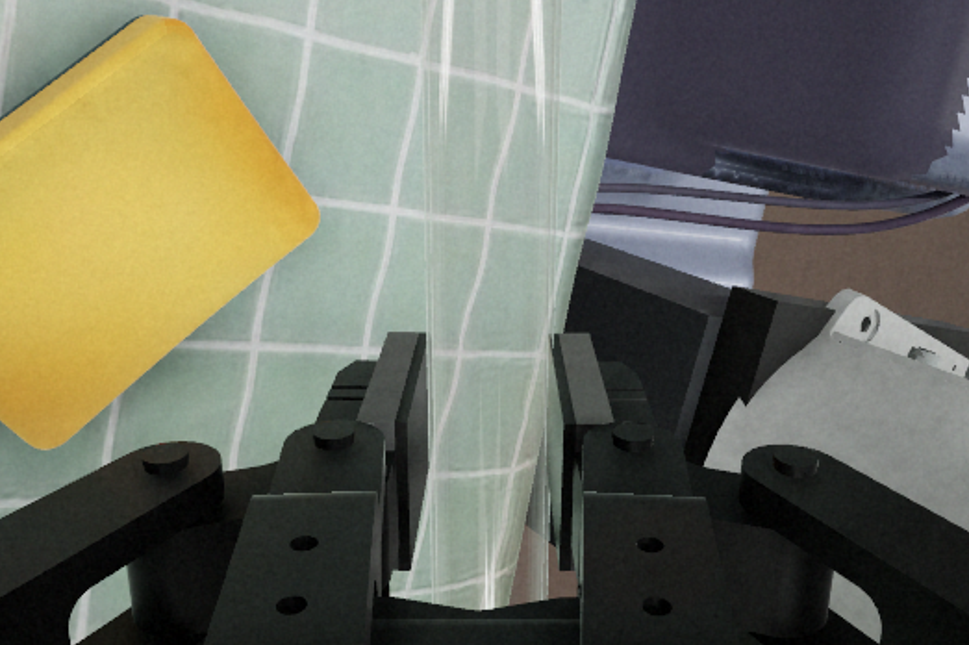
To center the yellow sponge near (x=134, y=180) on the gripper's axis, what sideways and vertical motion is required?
8.7 cm to the left / 1.8 cm up
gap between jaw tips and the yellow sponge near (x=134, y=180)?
12.7 cm
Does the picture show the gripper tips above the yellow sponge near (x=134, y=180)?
no
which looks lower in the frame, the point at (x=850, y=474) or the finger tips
the point at (x=850, y=474)
